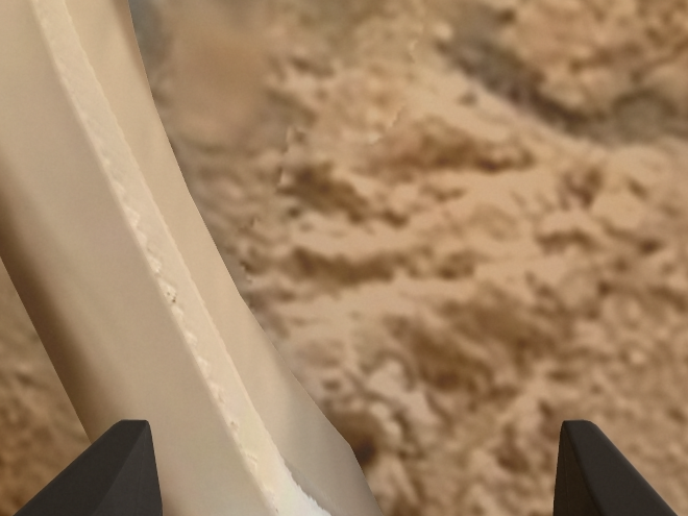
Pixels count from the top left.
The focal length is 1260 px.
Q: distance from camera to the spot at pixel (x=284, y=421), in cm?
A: That's 18.3 cm.
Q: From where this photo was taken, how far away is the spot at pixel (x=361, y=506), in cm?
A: About 19.6 cm.
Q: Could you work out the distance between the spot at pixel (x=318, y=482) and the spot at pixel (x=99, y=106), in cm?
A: Looks like 6.2 cm.
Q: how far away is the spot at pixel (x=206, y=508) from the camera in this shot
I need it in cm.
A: Around 17.0 cm.
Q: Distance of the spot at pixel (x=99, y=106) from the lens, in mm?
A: Approximately 173 mm.
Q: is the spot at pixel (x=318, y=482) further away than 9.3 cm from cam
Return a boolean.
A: true
